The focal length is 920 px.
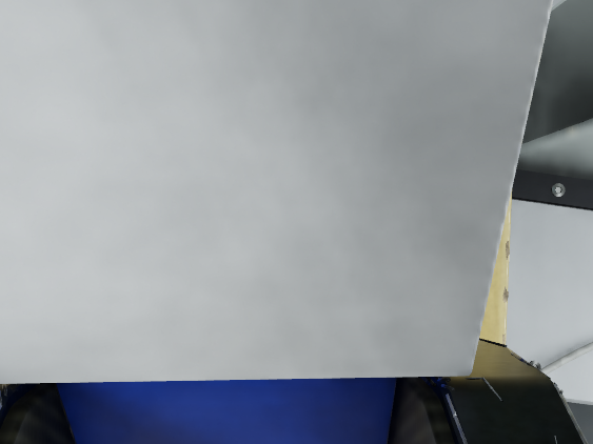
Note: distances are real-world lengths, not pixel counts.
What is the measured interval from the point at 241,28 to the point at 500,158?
1.4cm

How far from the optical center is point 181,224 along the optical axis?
0.155 feet

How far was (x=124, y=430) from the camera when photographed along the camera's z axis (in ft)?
0.222

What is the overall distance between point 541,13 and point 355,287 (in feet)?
0.060

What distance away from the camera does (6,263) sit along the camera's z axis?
0.049 meters

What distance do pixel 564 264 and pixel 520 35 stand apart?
0.816m

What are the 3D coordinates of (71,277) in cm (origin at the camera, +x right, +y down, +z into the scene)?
(-1.2, 0.3, 5.0)

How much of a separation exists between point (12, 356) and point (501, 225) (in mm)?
29

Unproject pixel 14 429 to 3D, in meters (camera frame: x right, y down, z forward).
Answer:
(-0.017, 0.013, 0.055)

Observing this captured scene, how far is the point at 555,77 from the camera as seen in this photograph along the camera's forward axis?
65.4 cm

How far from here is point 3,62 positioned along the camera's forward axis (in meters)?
0.040

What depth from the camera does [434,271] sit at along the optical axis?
0.050 m

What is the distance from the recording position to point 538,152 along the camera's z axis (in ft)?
2.288

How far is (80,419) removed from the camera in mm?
66

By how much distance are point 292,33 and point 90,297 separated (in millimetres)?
20

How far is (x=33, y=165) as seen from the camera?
4.4 centimetres

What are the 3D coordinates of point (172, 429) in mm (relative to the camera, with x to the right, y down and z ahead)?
(-9, 16, 68)
